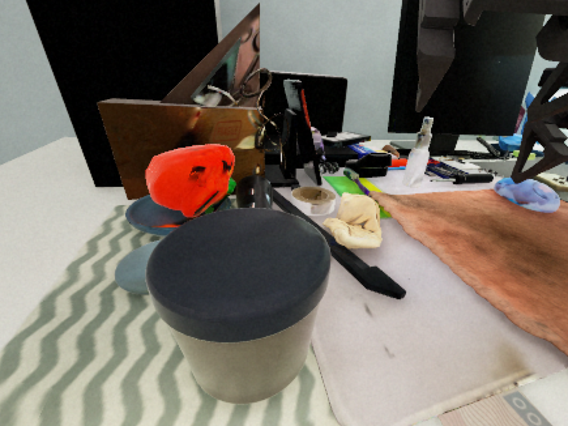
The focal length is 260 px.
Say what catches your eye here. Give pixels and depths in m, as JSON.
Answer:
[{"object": "tumbler", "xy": [213, 370], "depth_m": 0.113}, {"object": "tape roll", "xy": [321, 201], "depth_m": 0.305}, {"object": "light blue mouse", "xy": [538, 200], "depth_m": 0.308}]

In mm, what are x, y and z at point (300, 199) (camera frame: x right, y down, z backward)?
(23, -16, -310)

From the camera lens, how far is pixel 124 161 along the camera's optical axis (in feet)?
1.064

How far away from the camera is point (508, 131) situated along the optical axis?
0.524 m

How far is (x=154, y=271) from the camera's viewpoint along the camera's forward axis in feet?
0.355

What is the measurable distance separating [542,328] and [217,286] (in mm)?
211

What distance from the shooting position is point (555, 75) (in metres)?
0.171

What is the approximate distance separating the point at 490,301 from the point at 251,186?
251 mm

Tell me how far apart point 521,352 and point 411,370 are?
3.14 inches

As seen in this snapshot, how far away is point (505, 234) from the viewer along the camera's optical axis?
25.8 cm

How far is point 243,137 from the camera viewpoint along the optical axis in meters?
0.330

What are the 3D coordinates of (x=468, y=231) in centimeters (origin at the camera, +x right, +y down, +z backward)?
(20.3, 2.1, -25.6)

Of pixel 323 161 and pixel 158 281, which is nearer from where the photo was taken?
pixel 158 281

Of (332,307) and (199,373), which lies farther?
(332,307)

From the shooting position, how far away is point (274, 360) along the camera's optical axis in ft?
0.367

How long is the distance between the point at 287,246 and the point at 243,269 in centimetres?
2.5

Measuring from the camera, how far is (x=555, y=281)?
0.621 ft

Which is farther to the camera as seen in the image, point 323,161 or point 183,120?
point 323,161
